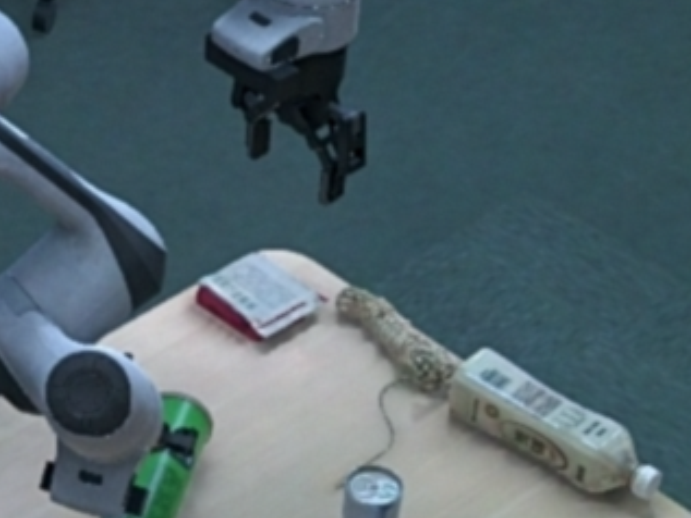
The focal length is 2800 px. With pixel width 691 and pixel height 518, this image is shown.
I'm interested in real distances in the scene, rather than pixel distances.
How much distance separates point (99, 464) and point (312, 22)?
41.5 centimetres

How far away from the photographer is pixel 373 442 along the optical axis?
2756 millimetres

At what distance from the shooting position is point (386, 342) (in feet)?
9.358

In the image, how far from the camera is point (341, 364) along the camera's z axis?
9.333 ft

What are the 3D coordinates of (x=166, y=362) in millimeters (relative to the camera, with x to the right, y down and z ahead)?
(-180, 105, 2822)

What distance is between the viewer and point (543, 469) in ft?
9.023

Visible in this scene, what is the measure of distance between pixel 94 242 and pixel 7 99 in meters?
0.361

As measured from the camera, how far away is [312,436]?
2755mm

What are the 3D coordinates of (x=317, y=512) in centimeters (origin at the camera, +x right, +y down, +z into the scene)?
(-2.7, 24.2, 267.1)

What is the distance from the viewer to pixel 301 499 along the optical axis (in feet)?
8.804

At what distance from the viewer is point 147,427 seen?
7.533 ft

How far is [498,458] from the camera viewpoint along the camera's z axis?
2756mm
